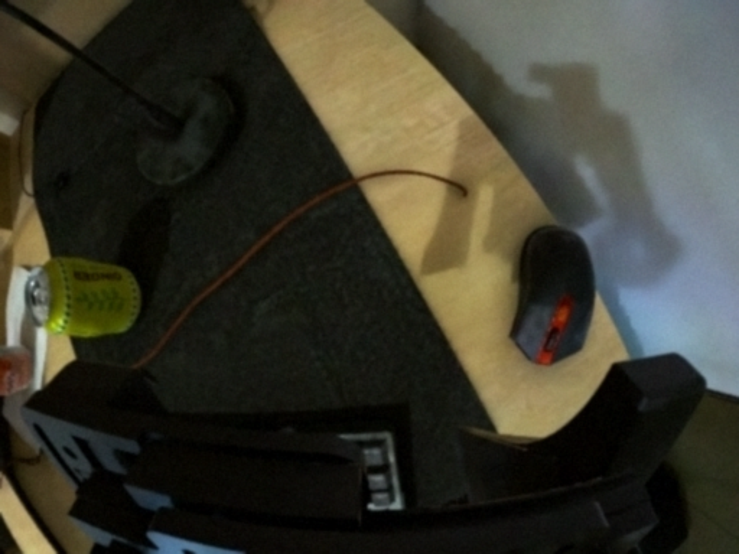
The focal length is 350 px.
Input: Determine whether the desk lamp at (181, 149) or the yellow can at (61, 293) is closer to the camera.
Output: The yellow can.
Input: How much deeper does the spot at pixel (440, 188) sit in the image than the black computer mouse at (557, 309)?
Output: 5.3 cm.
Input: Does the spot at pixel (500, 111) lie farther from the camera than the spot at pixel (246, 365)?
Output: Yes.
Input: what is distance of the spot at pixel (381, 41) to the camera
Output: 30.8 cm.
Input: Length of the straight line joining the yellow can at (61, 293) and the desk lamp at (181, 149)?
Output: 17.7 cm.
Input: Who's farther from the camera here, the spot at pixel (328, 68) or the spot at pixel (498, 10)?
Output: The spot at pixel (498, 10).
